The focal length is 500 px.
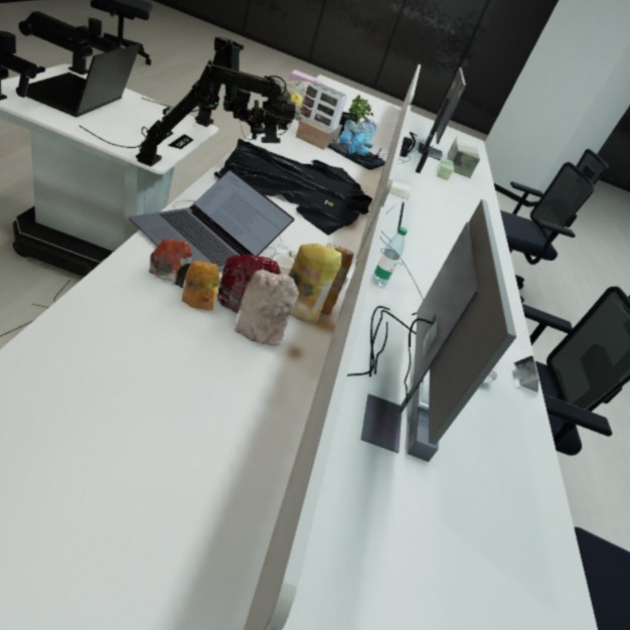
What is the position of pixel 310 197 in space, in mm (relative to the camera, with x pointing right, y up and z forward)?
(-19, 514, 2210)

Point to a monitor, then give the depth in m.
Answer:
(463, 288), 1.191 m

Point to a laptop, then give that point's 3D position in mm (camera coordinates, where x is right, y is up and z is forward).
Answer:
[66, 88], at (-1084, 990, 2236)

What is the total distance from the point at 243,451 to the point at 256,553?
9.03 inches

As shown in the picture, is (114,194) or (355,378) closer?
(355,378)

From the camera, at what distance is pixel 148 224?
5.392 ft

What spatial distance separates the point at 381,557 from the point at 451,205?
2099 millimetres

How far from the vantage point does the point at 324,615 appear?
34.42 inches

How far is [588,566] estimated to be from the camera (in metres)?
1.440

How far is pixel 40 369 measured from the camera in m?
1.102

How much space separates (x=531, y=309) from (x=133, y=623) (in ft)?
6.428

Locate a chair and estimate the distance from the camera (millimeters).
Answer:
(575,380), 1991 millimeters

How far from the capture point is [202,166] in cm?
387.6

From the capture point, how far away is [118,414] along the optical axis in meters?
1.073

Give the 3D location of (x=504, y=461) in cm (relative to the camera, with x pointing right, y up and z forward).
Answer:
(51.1, -39.4, 131.5)

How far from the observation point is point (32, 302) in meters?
2.273

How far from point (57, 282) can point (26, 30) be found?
1.166 metres

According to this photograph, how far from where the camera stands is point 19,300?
2259mm

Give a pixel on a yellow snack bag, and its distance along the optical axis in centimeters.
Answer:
(316, 283), 143.0 centimeters

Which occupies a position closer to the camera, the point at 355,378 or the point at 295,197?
the point at 355,378

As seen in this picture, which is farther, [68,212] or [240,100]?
[68,212]
